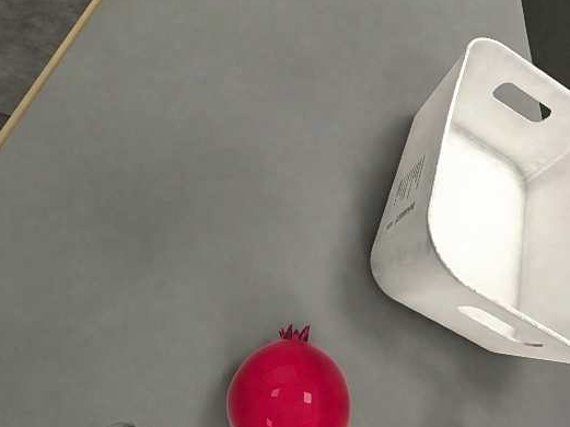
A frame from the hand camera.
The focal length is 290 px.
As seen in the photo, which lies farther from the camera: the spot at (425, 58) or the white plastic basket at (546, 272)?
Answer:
the spot at (425, 58)
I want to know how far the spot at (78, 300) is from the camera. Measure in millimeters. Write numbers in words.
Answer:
one hundred ninety-seven millimetres
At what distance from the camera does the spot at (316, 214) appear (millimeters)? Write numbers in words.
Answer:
two hundred eighty-six millimetres
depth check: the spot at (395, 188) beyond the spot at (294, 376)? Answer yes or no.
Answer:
yes
